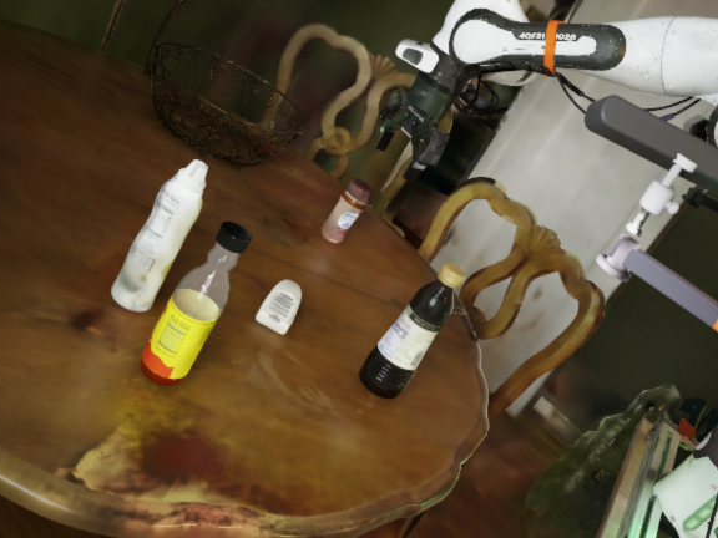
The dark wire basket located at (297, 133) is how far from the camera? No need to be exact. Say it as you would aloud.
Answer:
one hundred sixty centimetres
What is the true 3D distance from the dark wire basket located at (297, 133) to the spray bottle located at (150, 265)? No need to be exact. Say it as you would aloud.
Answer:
sixty-one centimetres
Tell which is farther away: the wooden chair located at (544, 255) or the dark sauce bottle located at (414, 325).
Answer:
the wooden chair
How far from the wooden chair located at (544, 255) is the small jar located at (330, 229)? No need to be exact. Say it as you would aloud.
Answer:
forty-three centimetres
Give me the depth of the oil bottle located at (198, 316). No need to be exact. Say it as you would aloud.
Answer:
ninety-five centimetres
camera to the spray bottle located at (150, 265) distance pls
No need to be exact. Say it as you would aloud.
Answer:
one hundred six centimetres
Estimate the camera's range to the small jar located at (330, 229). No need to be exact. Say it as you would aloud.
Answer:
one hundred fifty-five centimetres
